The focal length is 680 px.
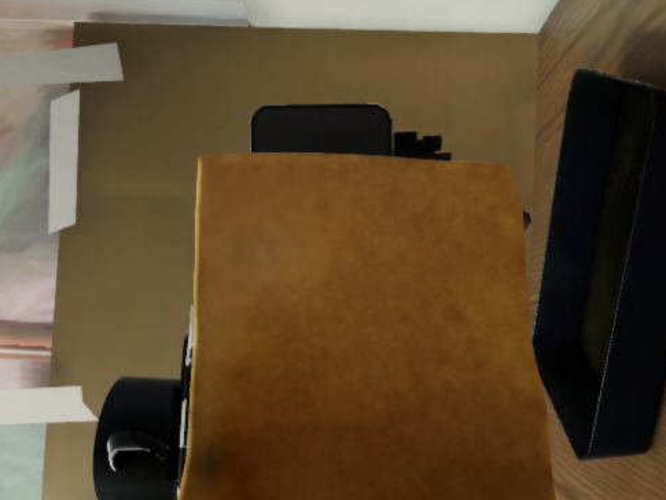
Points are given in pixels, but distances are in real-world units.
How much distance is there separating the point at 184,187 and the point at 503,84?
43.1cm

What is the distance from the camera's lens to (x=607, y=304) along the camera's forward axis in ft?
1.862

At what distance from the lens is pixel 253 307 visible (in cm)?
10.8

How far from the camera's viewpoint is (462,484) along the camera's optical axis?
9.3cm

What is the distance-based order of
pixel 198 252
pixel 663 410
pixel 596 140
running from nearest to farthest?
pixel 198 252, pixel 663 410, pixel 596 140

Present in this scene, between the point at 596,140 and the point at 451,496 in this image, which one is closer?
the point at 451,496

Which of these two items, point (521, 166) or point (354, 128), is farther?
point (521, 166)

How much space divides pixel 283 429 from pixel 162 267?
0.815m

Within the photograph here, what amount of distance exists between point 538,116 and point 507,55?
9.2 centimetres

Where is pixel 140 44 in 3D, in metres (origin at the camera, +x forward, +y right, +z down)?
(0.912, -0.255, -0.271)

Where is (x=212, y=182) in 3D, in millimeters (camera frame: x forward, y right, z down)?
(117, -21, -12)

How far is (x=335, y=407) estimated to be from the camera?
0.098 m

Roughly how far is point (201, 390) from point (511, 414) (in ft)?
0.150

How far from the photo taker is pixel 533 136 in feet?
2.871

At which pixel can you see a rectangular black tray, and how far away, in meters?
(593, 366), 0.591 meters

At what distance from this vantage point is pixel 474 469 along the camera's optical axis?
94 mm

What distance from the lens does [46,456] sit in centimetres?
86.4

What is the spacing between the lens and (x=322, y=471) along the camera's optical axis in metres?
0.094
